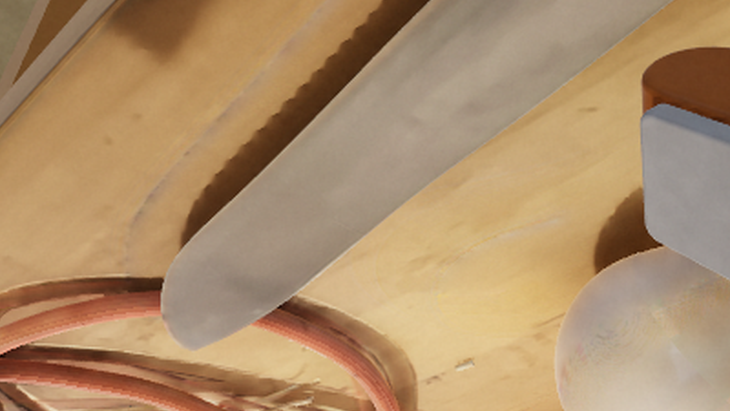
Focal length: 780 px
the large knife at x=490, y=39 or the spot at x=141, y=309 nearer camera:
The large knife at x=490, y=39
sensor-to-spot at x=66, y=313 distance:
8.4 inches
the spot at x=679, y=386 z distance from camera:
6.5 inches
